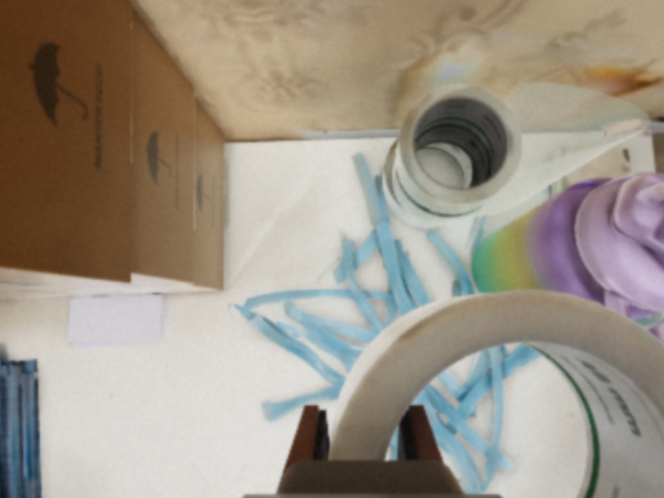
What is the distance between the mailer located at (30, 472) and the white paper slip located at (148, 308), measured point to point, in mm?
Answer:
222 mm.
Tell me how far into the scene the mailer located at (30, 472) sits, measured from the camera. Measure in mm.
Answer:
505 mm.
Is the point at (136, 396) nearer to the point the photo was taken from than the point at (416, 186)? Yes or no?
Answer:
No.
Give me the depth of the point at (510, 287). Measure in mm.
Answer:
382 mm.
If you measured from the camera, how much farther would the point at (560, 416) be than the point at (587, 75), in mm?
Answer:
65 mm.
